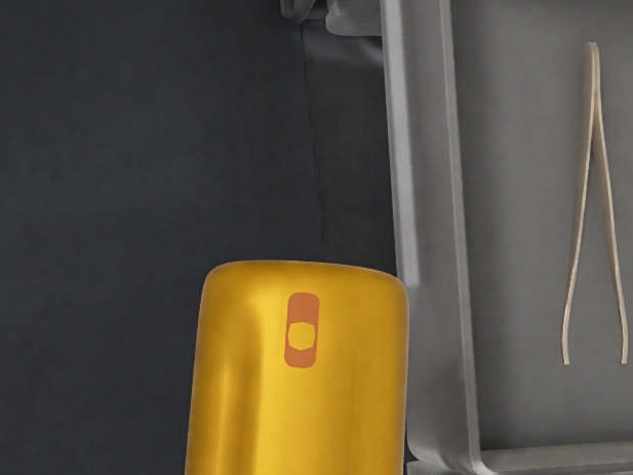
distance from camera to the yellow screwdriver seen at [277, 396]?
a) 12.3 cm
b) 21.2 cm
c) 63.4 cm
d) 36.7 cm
a)
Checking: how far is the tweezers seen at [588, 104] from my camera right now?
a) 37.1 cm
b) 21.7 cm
b)
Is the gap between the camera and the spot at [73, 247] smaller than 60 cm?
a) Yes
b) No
a)
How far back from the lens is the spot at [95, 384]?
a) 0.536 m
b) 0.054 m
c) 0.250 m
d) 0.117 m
c)
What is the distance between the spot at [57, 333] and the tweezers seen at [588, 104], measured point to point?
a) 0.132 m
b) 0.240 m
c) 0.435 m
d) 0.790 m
a)
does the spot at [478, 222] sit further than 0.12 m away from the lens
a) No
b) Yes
b)
